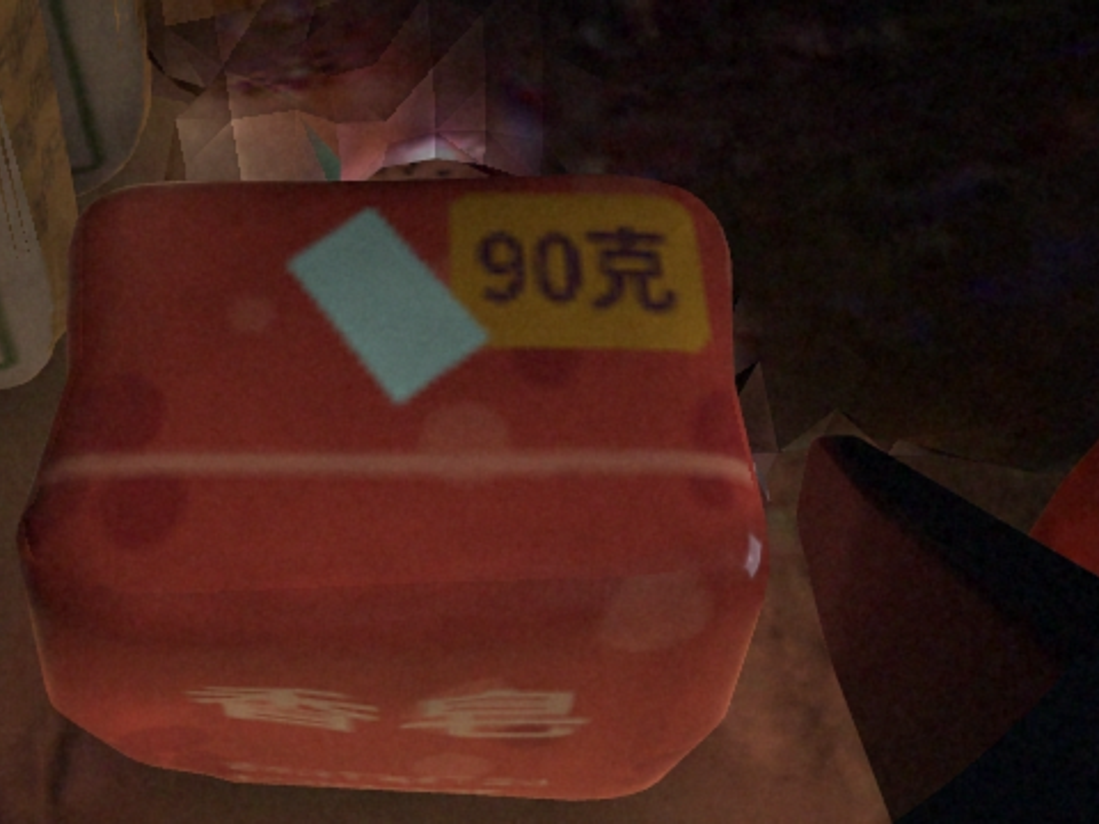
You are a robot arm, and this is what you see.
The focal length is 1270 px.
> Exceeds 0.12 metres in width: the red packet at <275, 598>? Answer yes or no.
no
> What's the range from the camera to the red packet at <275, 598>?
About 0.102 metres from the camera.
